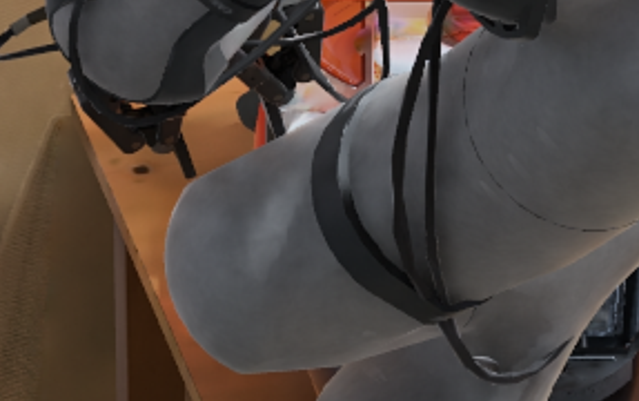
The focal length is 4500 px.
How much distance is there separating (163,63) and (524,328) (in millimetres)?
213

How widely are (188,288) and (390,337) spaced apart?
9.6 centimetres

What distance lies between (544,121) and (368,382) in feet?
1.084

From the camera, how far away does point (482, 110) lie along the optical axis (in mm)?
1915

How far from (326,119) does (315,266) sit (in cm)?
7.2

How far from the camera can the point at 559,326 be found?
6.976 ft

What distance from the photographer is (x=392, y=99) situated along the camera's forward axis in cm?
202.1

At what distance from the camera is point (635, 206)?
190.9cm

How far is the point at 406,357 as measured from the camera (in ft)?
7.141

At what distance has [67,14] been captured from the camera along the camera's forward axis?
2153mm

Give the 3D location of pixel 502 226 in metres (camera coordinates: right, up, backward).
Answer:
(0.079, -0.011, -1.955)

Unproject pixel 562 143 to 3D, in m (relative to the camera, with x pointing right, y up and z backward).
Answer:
(0.101, 0.024, -1.876)

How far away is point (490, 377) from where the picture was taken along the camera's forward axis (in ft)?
6.860

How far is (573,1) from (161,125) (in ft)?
2.062

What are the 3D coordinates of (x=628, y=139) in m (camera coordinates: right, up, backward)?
(0.128, 0.025, -1.855)

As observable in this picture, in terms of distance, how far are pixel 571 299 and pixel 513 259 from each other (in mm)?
142

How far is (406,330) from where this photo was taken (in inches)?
80.99

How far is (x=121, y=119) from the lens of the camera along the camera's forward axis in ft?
7.147
